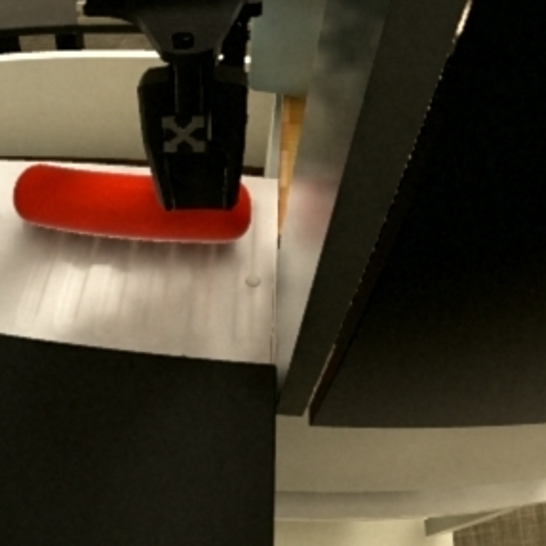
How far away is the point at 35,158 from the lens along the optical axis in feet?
1.32

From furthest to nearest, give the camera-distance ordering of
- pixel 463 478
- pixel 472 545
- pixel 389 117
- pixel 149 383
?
pixel 472 545 → pixel 463 478 → pixel 149 383 → pixel 389 117

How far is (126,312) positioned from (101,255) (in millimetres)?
33

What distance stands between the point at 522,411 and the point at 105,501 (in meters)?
0.15

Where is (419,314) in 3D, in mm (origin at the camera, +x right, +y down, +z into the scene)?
(35, 10, 106)

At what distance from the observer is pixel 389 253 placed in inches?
3.56

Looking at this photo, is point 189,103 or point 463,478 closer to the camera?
point 189,103

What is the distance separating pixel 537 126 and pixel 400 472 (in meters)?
0.41

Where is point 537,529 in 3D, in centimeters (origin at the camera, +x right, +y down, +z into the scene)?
(54.9, 55.0, 77.2)

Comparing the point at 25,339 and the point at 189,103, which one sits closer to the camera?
the point at 189,103

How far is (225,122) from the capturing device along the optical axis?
0.390ft

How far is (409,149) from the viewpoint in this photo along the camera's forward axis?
0.07 meters

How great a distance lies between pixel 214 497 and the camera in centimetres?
12.4

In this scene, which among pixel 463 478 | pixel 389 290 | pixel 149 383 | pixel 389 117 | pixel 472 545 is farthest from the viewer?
pixel 472 545

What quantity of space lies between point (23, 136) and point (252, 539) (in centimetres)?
40.5

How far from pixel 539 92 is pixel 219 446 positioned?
0.404 feet

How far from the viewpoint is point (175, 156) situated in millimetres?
137

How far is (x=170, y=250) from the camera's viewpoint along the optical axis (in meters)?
0.20

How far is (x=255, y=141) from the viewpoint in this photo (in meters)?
0.40

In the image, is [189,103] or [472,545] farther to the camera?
[472,545]

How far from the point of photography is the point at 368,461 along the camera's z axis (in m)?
0.37

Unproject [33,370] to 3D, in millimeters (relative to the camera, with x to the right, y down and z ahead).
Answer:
(-81, 32, 141)

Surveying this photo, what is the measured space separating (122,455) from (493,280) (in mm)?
113
